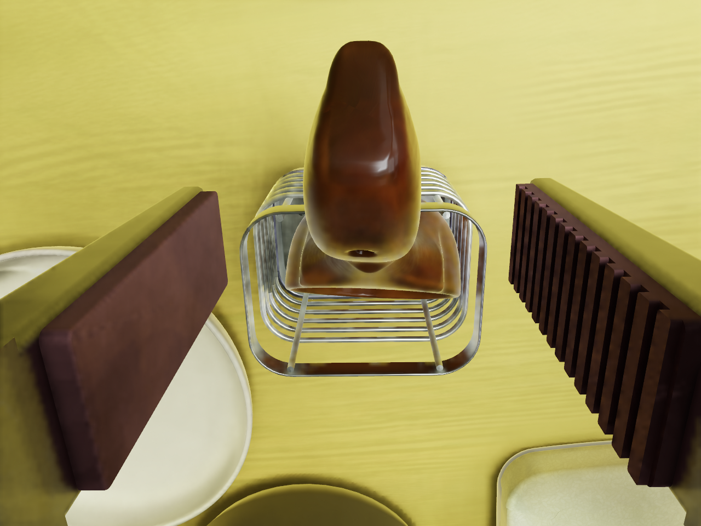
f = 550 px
How much greater is the camera distance to pixel 137,523 than to the silver wire utensil holder at 276,226? Give it in m. 0.074 m
From this vantage point, how far off is pixel 63,269? Give it in m. 0.065 m
Find the depth of pixel 666,244. Give it in m. 0.067 m
Which lies at a shorter distance from the camera: pixel 158,520 or pixel 329,284? pixel 329,284
How far away from the viewer does pixel 150,244 sit? Give it in m. 0.075 m
